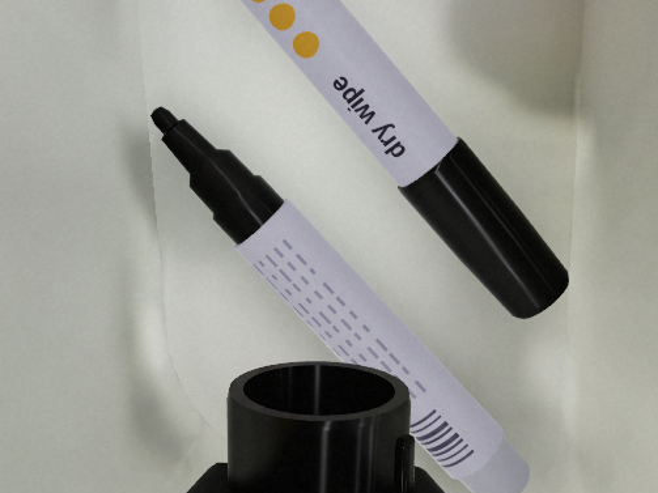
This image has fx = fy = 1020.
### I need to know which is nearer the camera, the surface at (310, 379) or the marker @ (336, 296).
the surface at (310, 379)

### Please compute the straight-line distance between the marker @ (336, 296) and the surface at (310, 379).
117 millimetres

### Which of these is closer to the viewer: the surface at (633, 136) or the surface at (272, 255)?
the surface at (633, 136)

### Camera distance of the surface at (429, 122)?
221 millimetres

